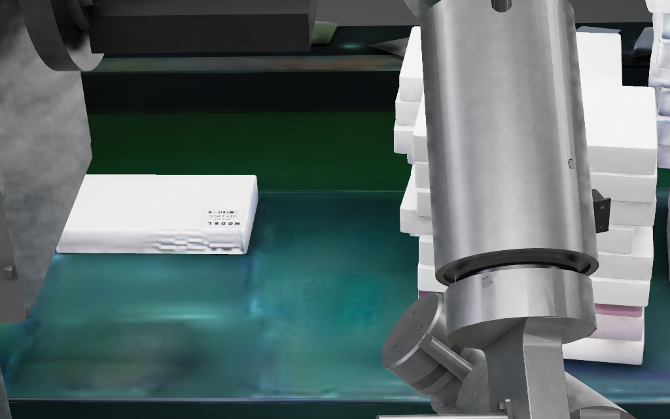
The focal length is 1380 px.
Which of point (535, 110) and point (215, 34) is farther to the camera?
point (215, 34)

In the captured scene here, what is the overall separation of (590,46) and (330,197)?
34.9 cm

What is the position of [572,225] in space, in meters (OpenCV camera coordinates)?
(0.093, 0.006, 0.537)

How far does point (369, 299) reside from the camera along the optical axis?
1.323 m

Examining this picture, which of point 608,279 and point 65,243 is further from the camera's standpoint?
point 65,243

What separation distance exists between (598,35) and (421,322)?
613 mm

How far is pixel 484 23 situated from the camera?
1.835 feet

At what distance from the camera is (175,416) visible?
1223 millimetres

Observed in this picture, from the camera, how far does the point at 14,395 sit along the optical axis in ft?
4.014

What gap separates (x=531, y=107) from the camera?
1.795ft

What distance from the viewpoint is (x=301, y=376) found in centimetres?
123.1

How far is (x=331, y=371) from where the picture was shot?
123.4 cm

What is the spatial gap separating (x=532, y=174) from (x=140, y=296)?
2.798ft

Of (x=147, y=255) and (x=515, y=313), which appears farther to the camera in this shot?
(x=147, y=255)

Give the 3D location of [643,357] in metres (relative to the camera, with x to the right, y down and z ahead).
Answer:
(0.277, 0.132, 1.234)

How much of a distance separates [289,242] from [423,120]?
31.0cm

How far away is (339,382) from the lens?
4.005 feet

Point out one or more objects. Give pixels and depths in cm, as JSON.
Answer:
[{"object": "pack", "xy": [184, 216], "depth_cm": 140.4}]
